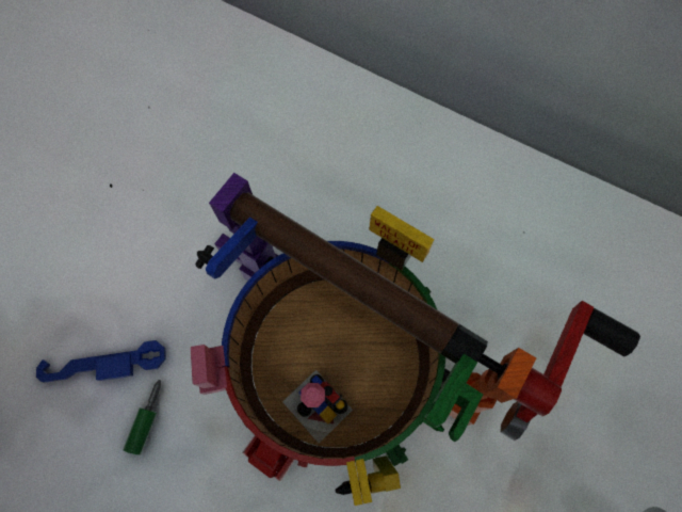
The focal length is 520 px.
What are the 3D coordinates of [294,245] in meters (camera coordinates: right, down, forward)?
(-0.035, -0.008, 0.397)

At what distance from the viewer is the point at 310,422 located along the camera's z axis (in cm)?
49.4

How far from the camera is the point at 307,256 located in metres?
0.395

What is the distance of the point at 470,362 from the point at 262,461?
217 mm

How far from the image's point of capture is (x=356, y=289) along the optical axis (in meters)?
0.386

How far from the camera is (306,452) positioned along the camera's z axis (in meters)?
0.468

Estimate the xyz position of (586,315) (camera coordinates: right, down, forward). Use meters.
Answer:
(0.184, 0.044, 0.391)

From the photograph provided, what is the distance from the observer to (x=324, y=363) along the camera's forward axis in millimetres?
514

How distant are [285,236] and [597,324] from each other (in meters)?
0.242

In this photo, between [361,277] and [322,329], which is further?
[322,329]

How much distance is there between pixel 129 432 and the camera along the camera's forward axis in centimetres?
52.5

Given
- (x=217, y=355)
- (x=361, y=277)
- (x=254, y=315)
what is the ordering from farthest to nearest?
(x=254, y=315), (x=217, y=355), (x=361, y=277)

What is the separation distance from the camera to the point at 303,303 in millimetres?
536

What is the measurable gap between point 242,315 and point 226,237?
0.431ft

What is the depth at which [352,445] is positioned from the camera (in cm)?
48.1

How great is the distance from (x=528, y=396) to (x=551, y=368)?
0.030m

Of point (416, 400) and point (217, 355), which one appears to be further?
point (416, 400)
